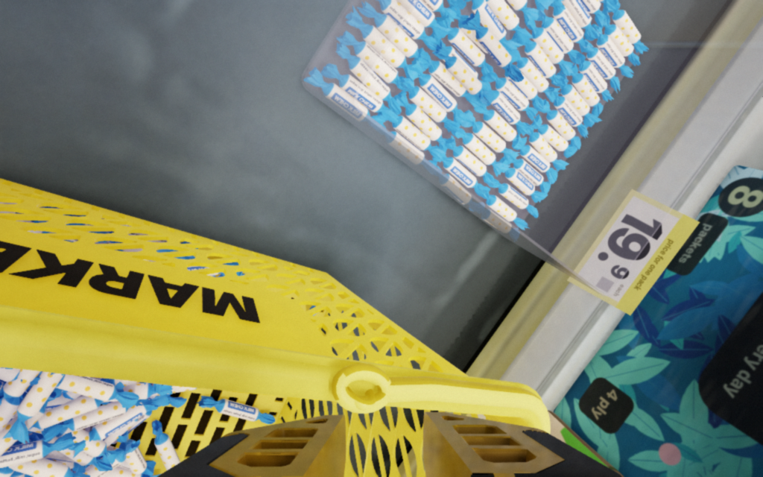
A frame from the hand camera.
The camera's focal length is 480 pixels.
sideways and up-down gripper shift to the spot at pixel column 510, row 98: Right: 5 in; up: 5 in
the spot at pixel column 741, row 388 fingertip range: 13 in
required TCP move to reach the spot at pixel column 37, row 241: Left: 7 in; up: 2 in; forward: 4 in
the spot at pixel column 510, row 98 forward distance from tips along the tool axis: 12 in
